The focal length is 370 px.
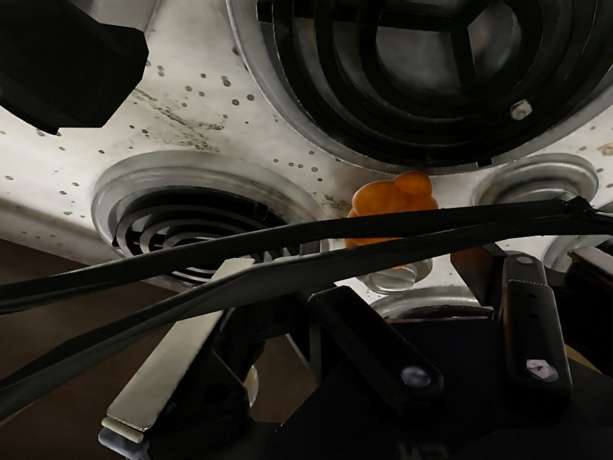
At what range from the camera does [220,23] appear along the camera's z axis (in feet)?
0.40

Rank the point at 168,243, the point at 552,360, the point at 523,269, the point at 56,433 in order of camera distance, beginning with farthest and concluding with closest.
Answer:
the point at 56,433 > the point at 168,243 > the point at 523,269 > the point at 552,360

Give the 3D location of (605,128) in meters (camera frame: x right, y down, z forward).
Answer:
(0.119, -0.040, 0.139)

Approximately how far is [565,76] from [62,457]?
0.30 m

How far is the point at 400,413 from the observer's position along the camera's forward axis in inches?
2.72

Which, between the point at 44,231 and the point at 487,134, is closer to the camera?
the point at 487,134

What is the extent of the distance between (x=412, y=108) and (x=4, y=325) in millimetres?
263

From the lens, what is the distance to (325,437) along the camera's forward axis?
0.222 feet

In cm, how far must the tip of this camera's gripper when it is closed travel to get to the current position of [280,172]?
5.8

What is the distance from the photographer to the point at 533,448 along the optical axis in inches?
1.49

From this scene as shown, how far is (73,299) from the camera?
0.26 m

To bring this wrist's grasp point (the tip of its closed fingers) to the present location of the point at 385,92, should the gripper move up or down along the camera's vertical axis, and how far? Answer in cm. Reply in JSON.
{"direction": "up", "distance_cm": 4.6}

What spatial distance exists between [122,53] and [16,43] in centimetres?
1.2

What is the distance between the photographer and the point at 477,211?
56 millimetres

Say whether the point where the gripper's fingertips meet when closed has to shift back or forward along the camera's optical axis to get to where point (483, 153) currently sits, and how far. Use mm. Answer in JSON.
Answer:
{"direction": "back", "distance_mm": 38}

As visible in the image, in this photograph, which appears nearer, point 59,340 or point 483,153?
point 483,153

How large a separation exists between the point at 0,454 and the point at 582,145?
12.85 inches

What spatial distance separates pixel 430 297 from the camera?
10.27 inches

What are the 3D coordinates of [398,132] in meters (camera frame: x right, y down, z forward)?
(0.033, -0.034, 0.129)

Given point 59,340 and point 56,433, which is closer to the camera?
point 56,433

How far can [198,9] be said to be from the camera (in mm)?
120

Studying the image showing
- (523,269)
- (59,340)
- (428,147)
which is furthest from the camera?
(59,340)

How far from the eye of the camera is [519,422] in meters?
0.07

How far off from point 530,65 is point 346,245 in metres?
0.12

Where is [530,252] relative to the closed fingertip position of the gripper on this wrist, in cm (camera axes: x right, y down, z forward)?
(9.9, 1.1, 4.5)

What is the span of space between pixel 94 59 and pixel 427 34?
0.10 meters

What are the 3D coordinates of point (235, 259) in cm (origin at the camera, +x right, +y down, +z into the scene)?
(-2.2, 0.9, 11.9)
